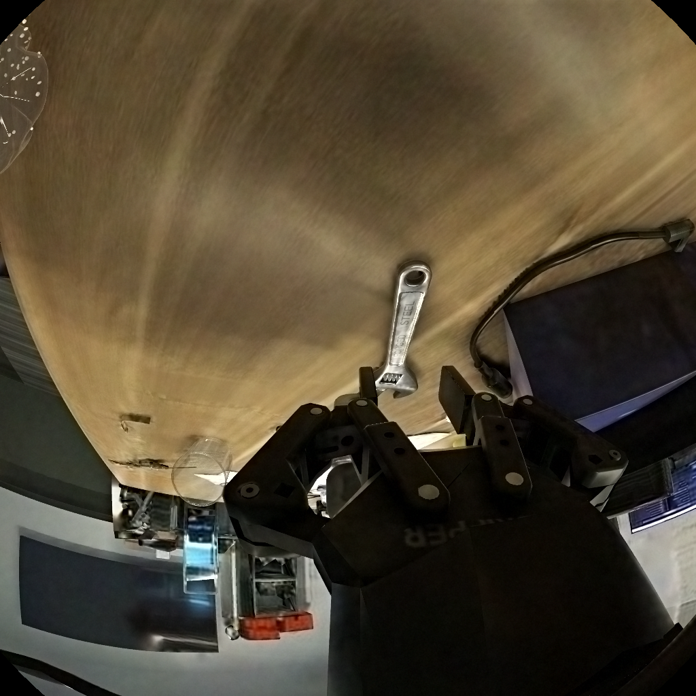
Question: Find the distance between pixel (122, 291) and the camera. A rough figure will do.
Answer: That's 0.15m.

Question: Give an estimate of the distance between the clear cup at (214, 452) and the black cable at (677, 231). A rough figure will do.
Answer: Approximately 0.50m.

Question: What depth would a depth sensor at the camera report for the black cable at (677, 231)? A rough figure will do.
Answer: Looks like 0.11m.

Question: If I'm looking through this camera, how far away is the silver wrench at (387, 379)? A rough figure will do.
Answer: It's roughly 0.24m from the lens.

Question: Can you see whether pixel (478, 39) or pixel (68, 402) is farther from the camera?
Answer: Pixel (68, 402).

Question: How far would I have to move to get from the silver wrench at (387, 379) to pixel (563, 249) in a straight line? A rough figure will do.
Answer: Best guess: 0.16m.

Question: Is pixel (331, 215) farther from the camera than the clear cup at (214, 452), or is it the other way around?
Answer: The clear cup at (214, 452) lies farther out.

